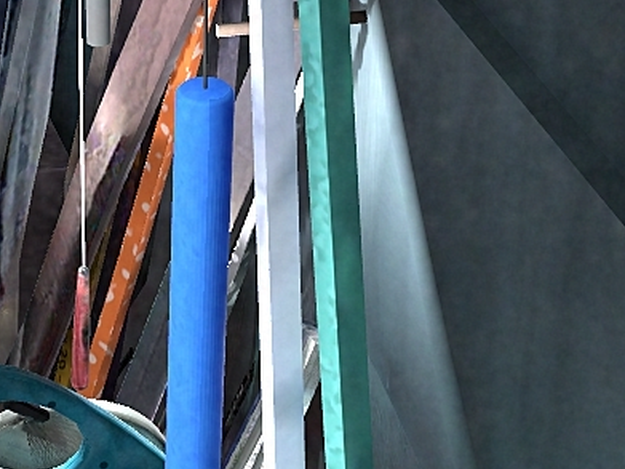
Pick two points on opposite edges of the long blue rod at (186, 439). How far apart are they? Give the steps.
Real size: about 4.5 cm
Edge pixels: (166, 439), (222, 441)
Size in pixels = sqrt((222 - 166)^2 + (441 - 439)^2) = 56 px
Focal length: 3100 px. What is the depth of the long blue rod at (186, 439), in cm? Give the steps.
Depth = focal length * real size / size in pixels = 3100 * 4.5 / 56 = 249.1 cm
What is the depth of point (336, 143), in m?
2.417
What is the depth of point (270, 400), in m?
2.481
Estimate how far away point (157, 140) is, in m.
3.617
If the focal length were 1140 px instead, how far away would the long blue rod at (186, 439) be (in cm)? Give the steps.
Depth = focal length * real size / size in pixels = 1140 * 4.5 / 56 = 91.6 cm
